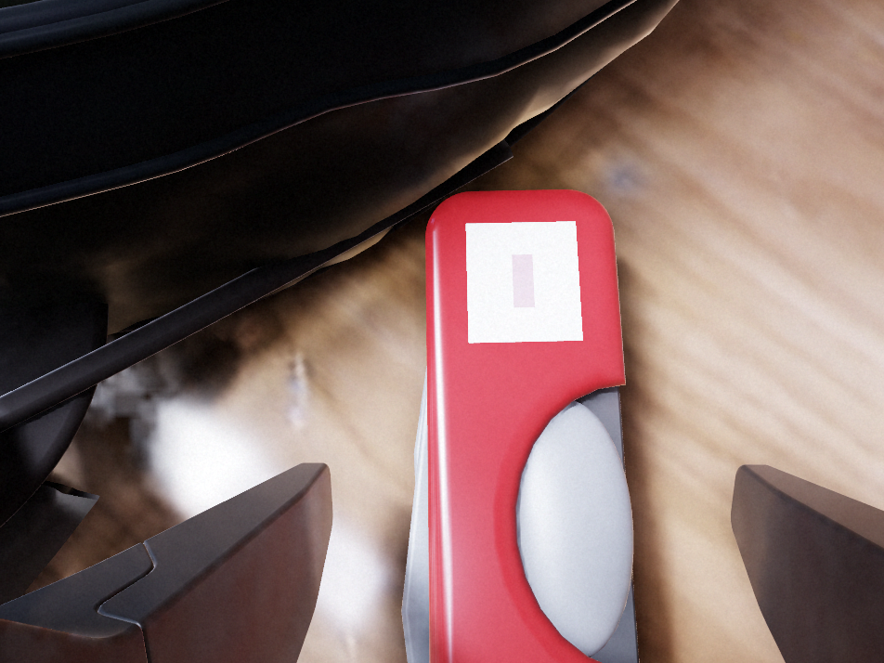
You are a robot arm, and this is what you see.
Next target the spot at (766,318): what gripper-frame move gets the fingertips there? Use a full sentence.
The TCP reaches the spot at (766,318) after a tool-frame translation of 46 millimetres right, 19 millimetres up and 34 millimetres forward.
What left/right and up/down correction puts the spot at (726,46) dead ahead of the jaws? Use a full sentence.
To point right at the spot at (726,46), I need to shift 43 millimetres right and 69 millimetres up.
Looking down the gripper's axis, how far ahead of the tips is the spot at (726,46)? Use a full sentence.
The along-axis distance from the fingertips to the spot at (726,46) works out to 65 millimetres.
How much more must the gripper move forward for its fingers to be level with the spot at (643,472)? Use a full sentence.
Projected onto the approach axis, the distance from the fingertips to the spot at (643,472) comes to 19 millimetres.
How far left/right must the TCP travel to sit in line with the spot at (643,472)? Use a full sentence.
To line the gripper up with the spot at (643,472), it needs to move 21 millimetres right.
